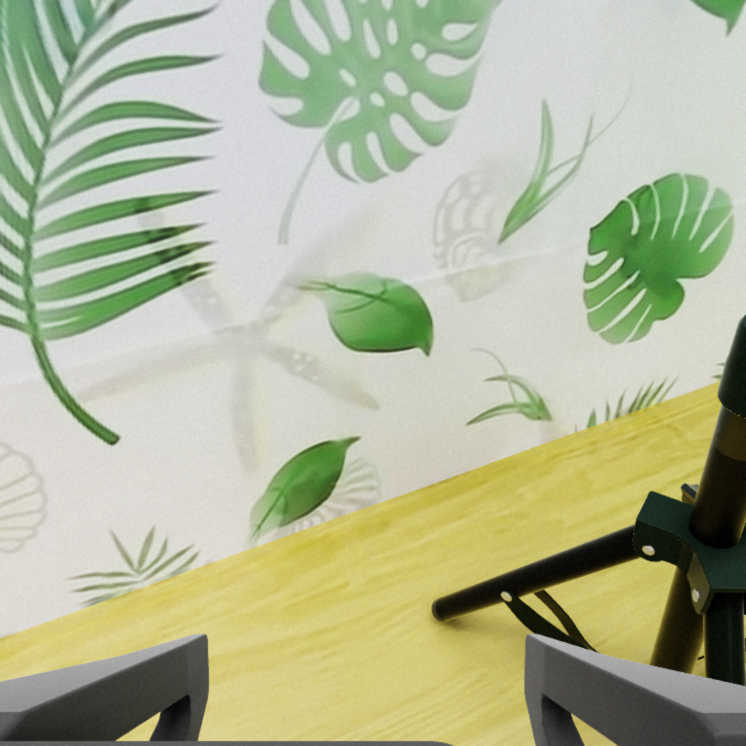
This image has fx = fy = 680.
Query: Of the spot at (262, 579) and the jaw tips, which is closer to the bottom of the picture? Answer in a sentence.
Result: The jaw tips are closer to the bottom edge than the spot at (262, 579).
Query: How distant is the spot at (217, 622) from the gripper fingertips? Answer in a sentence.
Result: Measured from the fingertips, the spot at (217, 622) is 0.398 metres away.
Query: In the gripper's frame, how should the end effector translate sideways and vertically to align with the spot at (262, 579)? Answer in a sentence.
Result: The alignment correction needed for the spot at (262, 579) in the end effector's frame is 0.086 metres to the left and 0.145 metres down.
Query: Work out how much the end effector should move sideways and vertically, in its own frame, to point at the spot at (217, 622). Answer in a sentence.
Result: Aligning the claw with the spot at (217, 622) in the end effector's frame takes 0.116 metres to the left and 0.165 metres down.
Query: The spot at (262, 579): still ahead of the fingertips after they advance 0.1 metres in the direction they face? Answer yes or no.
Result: yes
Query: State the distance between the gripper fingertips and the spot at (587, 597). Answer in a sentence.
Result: Right now, the spot at (587, 597) is 0.398 metres from the gripper tips.
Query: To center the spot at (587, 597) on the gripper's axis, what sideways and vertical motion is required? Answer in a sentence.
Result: Aligning the claw with the spot at (587, 597) in the gripper's frame takes 0.160 metres to the right and 0.143 metres down.
